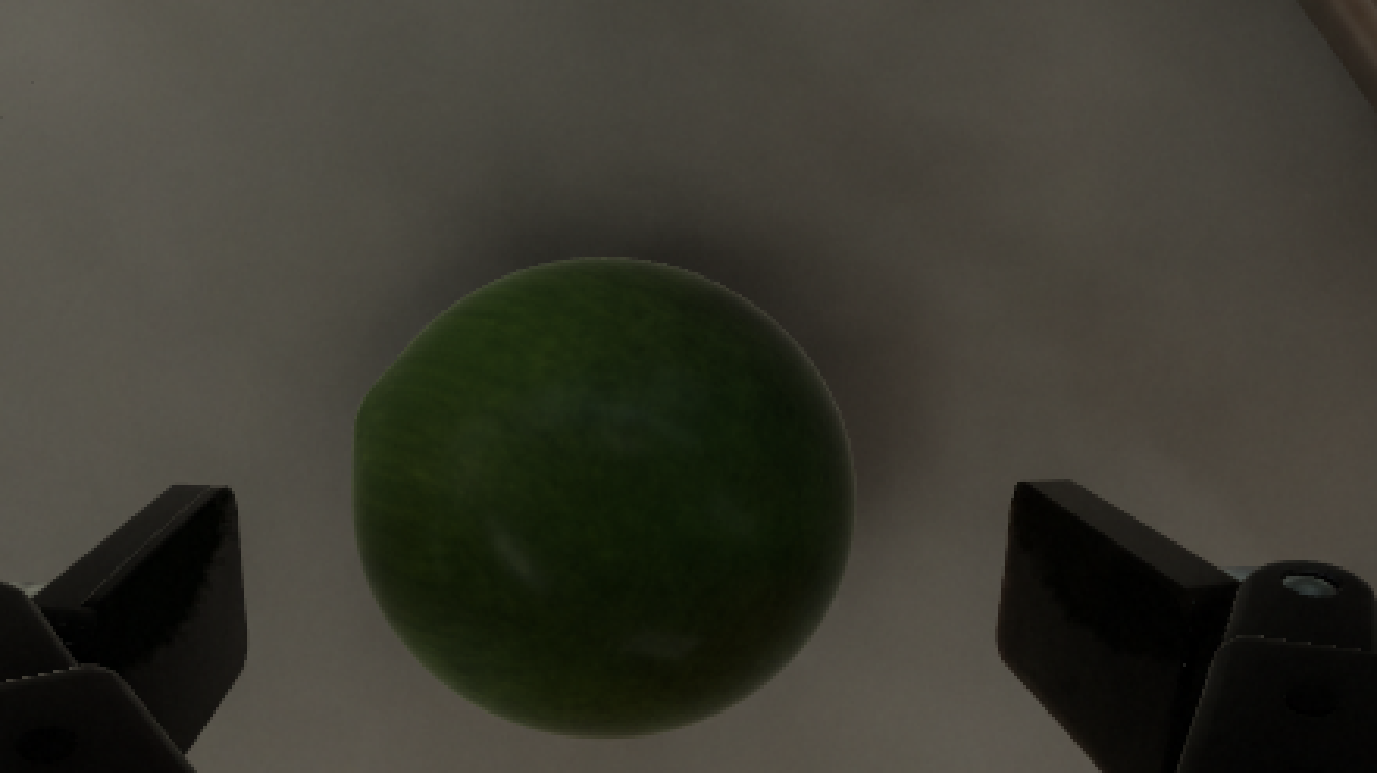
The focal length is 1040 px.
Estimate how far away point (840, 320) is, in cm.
15.1
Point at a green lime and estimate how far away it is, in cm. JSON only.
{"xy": [530, 474], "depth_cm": 9.9}
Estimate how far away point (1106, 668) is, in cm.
8.2
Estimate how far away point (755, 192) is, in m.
0.145
